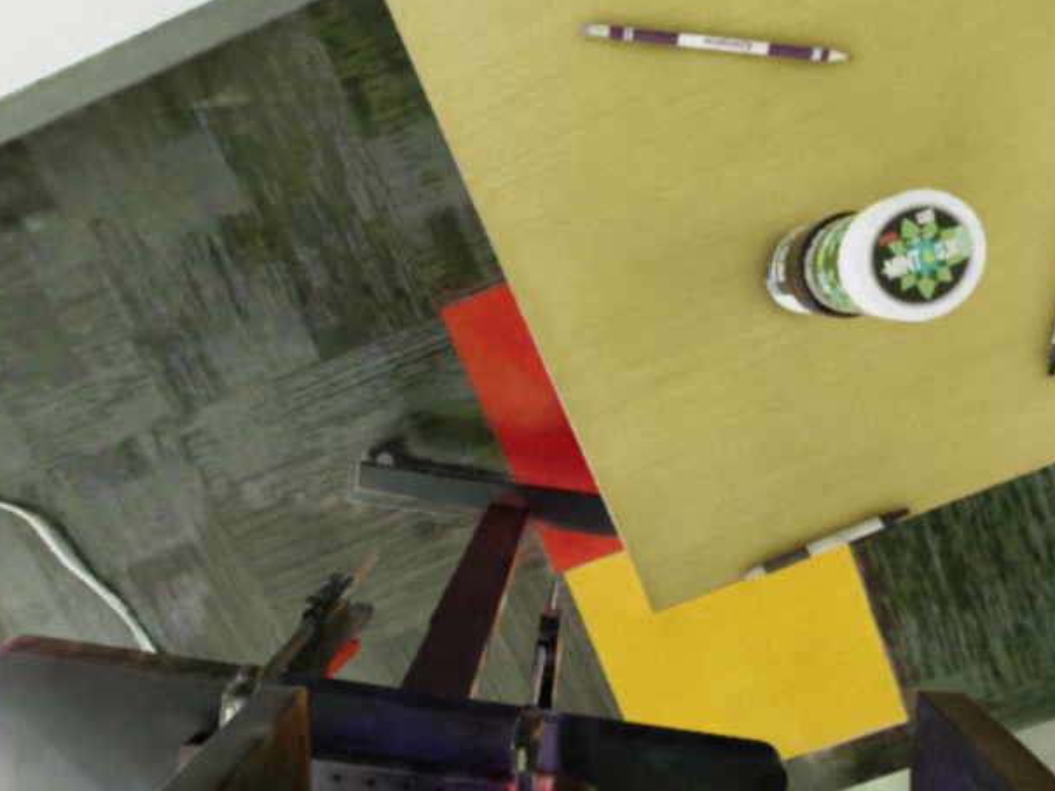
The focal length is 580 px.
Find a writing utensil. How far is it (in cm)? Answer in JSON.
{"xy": [593, 32], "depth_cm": 39.9}
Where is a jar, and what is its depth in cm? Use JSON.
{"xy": [772, 262], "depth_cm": 40.8}
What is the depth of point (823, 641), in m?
1.296
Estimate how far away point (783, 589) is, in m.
1.275
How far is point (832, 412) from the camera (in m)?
0.450
